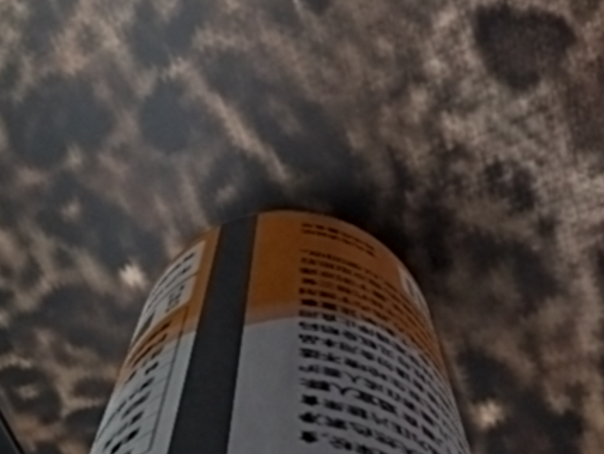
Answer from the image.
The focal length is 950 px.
the point at x=551, y=224 depth value (m) ... 0.184
the point at x=562, y=151 depth value (m) ... 0.178
the point at x=531, y=231 depth value (m) ... 0.185
the point at x=411, y=92 depth value (m) ... 0.176
the point at x=272, y=427 depth value (m) ... 0.101
the point at x=92, y=371 depth value (m) ... 0.206
